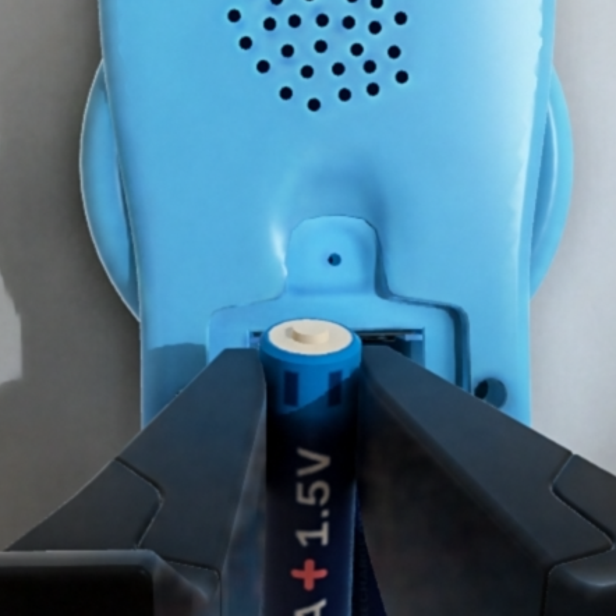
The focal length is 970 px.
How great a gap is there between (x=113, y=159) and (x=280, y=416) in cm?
4.6

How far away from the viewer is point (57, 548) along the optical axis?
0.062m

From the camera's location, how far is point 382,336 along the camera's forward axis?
0.437 feet

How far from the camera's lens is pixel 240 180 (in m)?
0.125

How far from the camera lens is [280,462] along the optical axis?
10.5 cm

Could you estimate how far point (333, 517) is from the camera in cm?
10.7

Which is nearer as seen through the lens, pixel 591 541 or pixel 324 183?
pixel 591 541

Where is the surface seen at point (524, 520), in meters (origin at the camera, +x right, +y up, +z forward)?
(0.014, -0.014, 0.068)

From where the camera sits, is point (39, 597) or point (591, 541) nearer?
point (39, 597)

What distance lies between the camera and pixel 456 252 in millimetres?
128

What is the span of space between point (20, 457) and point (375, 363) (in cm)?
7.5

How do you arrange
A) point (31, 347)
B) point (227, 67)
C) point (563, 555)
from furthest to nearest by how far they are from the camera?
point (31, 347) → point (227, 67) → point (563, 555)

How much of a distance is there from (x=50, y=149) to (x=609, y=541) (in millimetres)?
112

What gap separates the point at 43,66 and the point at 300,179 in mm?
53

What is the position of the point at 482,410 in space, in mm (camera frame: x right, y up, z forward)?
(15, -9, 89)

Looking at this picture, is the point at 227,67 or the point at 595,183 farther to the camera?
the point at 595,183

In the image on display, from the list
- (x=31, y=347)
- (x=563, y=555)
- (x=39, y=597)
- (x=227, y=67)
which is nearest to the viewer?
(x=39, y=597)

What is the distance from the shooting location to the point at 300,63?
12.4cm

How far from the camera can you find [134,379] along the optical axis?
15.4 centimetres

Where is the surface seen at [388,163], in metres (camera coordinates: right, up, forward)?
(0.010, 0.019, 0.127)

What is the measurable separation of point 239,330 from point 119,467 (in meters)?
0.055

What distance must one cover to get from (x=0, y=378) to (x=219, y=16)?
6.8 cm

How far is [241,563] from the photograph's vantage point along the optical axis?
75mm
